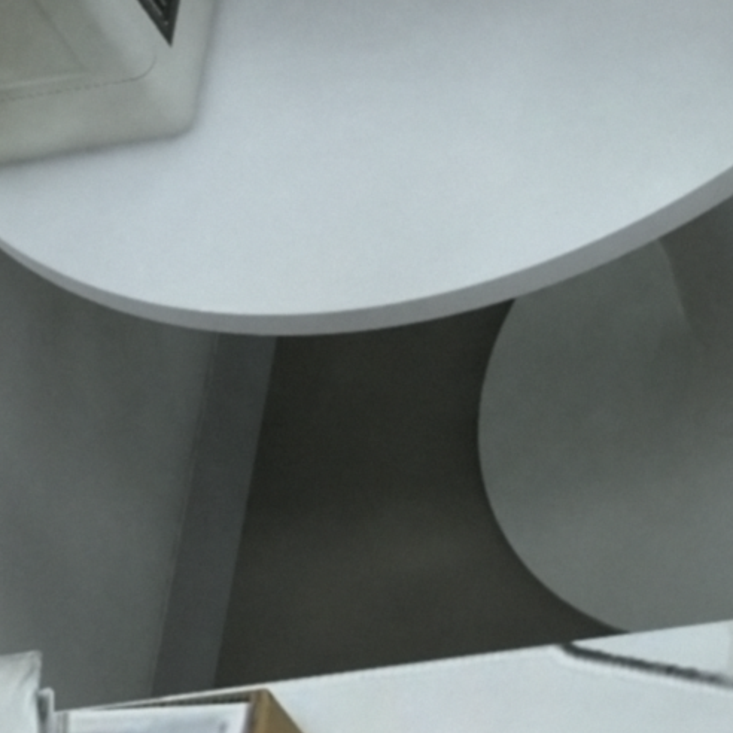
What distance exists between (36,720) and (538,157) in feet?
1.75

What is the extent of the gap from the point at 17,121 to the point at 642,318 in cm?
83.1

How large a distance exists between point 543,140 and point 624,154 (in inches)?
2.50

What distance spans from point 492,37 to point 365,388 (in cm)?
91.3

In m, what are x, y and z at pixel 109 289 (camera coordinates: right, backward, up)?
(-0.173, -3.366, 0.052)

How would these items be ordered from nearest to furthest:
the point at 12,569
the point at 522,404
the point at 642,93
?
1. the point at 642,93
2. the point at 12,569
3. the point at 522,404

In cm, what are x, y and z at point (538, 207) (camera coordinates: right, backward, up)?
(11.2, -325.4, 10.3)

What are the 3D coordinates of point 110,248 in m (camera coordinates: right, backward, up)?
(-0.173, -3.387, 0.080)

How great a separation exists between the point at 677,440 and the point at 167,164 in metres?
0.74

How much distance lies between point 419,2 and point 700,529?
2.374 ft

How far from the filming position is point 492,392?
163.90 inches

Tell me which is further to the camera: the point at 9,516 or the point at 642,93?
the point at 9,516

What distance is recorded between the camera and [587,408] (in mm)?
4090

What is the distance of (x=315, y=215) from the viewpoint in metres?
3.33

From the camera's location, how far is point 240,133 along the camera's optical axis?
3.40m

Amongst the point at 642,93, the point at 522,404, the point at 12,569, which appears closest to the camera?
the point at 642,93

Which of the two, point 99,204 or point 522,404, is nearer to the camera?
point 99,204

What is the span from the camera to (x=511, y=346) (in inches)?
164.64

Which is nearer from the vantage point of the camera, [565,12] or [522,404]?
[565,12]

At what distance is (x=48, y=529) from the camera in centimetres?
388.4

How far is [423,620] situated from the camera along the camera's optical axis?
13.342ft

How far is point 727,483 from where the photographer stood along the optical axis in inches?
156.63

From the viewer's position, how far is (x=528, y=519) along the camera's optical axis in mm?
4069
